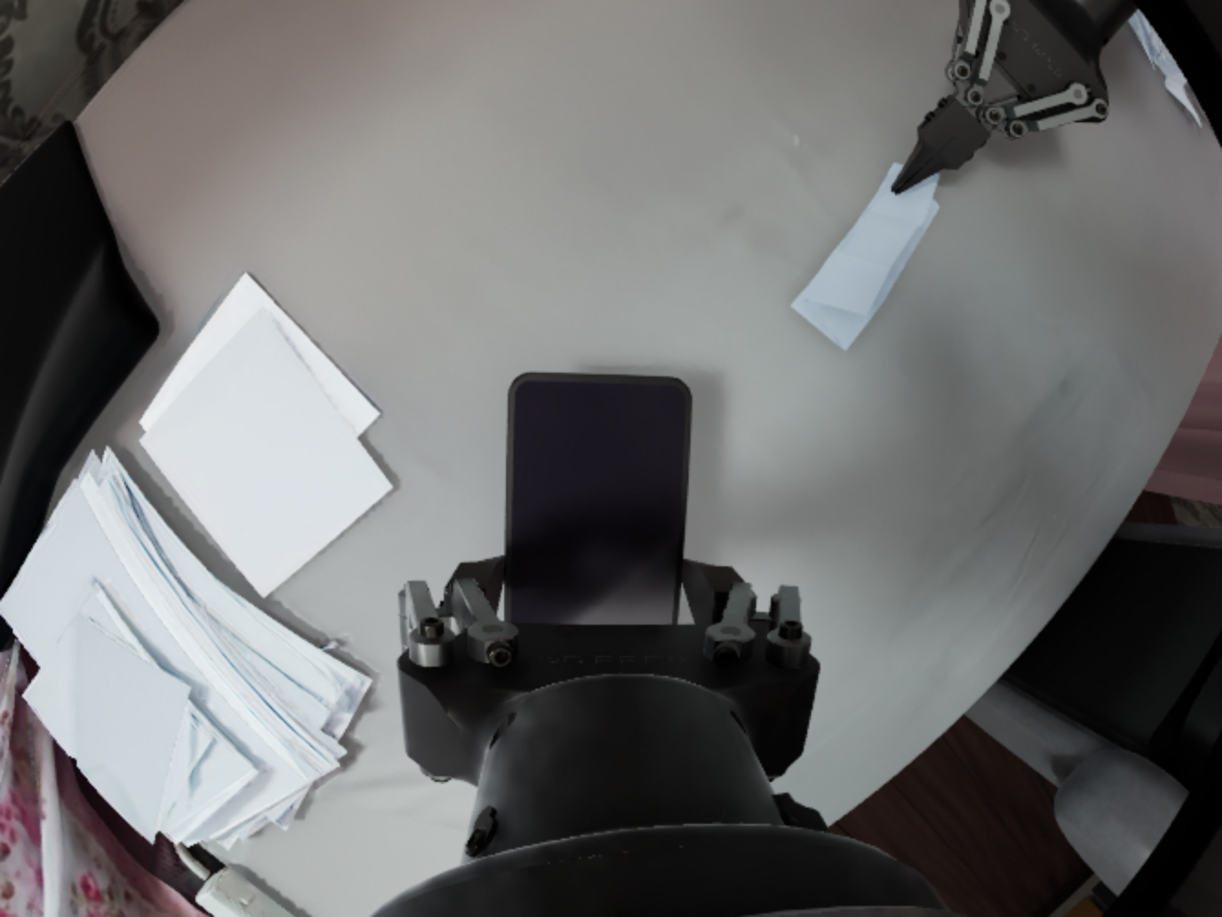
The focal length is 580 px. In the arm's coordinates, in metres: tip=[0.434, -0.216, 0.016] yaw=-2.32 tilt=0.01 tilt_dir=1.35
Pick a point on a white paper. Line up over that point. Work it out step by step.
White paper: at (852, 276)
Where the gripper would land: (590, 539)
Gap right in the picture ~ 0.117 m
Gap up in the picture ~ 0.125 m
Picture right, in the arm's axes = (cos(yaw), sin(yaw)) = (cos(-2.32), sin(-2.32)) = (-0.681, -0.732)
Picture up, in the arm's axes = (-sin(yaw), cos(yaw)) = (0.732, -0.681)
Move = gap right * picture right + gap up * picture up = 0.117 * (-0.681, -0.732) + 0.125 * (0.732, -0.681) = (0.012, -0.171) m
Goal = tip + move = (0.434, -0.216) + (0.012, -0.171) = (0.446, -0.387) m
Length of the move = sqrt(0.012**2 + (-0.171)**2) = 0.171 m
Lined up before moving (within 0.02 m)? 0.171 >= 0.02, so no
